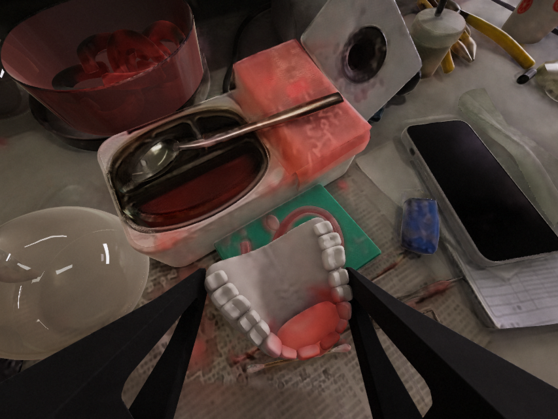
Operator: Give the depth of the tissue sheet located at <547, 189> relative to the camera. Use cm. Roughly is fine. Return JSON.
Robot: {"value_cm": 20}
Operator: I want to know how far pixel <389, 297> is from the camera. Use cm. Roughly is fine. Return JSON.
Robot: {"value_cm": 8}
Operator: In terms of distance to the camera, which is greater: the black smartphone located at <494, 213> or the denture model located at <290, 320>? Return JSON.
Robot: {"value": "black smartphone"}
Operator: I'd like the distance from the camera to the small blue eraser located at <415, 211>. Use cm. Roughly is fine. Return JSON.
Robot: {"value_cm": 19}
